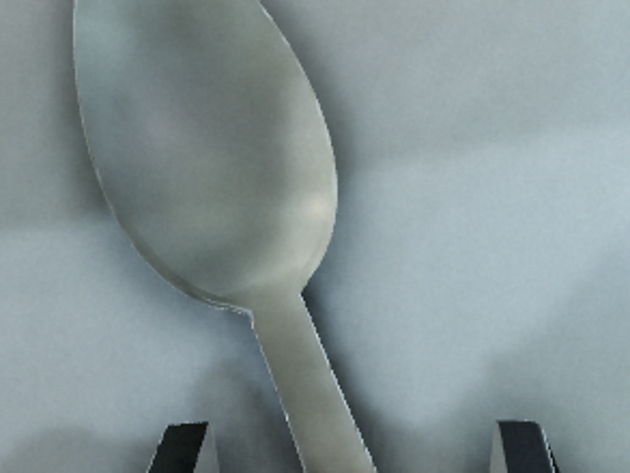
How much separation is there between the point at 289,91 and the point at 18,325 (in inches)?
2.31

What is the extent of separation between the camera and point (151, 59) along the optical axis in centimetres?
13.0

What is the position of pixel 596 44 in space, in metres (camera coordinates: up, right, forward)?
(0.036, 0.053, 0.130)

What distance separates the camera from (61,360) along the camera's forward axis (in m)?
0.118

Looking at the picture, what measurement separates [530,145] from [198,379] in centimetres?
6.9

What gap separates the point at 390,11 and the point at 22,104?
7.0cm

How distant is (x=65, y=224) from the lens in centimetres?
12.5

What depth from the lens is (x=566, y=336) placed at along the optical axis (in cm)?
11.4

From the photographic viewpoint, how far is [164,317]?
0.119 m

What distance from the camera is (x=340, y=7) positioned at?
136 millimetres

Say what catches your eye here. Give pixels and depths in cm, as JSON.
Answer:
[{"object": "spoon", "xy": [201, 149], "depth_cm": 12.5}]

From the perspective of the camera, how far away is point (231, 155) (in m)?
0.124

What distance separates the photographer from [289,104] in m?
0.123

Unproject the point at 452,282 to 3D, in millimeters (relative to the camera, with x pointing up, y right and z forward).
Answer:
(-8, 23, 118)

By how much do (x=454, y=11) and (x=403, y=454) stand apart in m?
0.081
